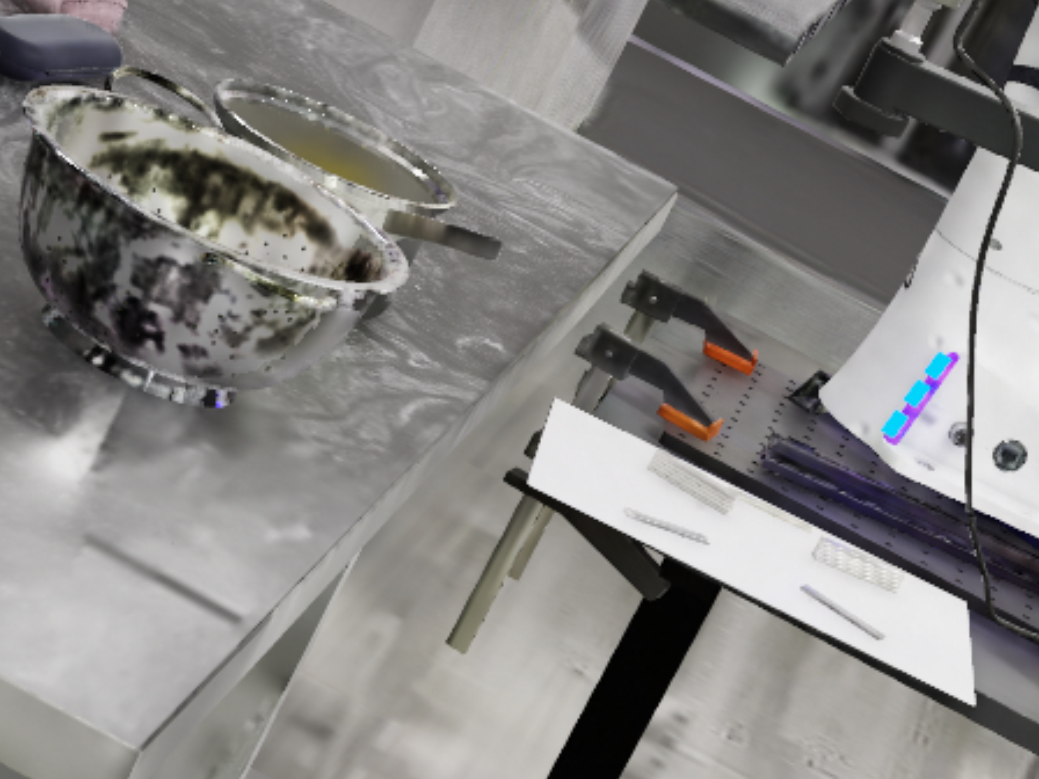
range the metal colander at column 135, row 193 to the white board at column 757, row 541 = 1.5 ft
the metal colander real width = 0.7 ft
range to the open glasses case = 8.3 ft
